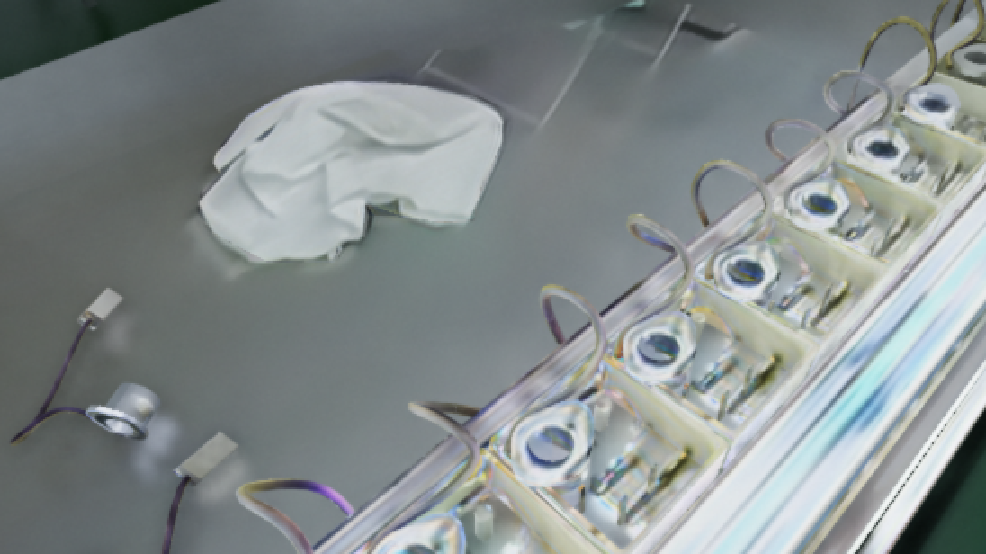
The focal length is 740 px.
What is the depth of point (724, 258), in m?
0.264
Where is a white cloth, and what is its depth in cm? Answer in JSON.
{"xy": [331, 162], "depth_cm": 52.4}
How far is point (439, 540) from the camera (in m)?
0.190
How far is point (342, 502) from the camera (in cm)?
24.7
